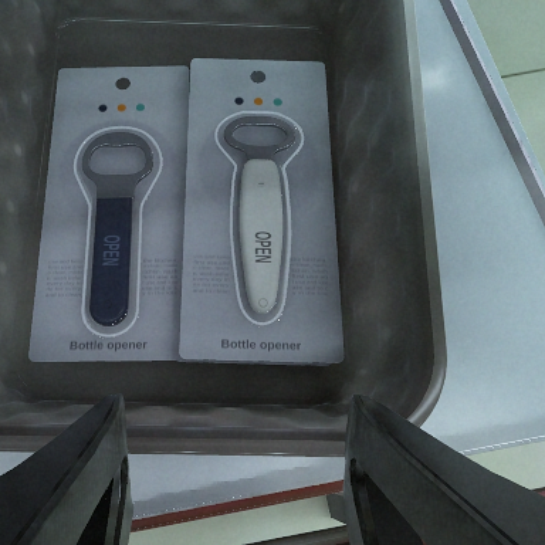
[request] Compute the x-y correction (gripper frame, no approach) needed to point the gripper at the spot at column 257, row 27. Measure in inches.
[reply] right: 1.0 in, then up: 3.0 in
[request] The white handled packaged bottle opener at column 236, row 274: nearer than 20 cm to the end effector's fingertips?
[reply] yes
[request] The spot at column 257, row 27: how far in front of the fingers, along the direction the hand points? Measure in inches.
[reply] 9.8 in
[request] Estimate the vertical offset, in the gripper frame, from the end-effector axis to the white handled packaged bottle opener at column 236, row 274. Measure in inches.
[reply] down: 1.1 in
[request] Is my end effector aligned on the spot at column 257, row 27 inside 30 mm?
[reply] no
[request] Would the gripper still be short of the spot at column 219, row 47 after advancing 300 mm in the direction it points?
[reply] no
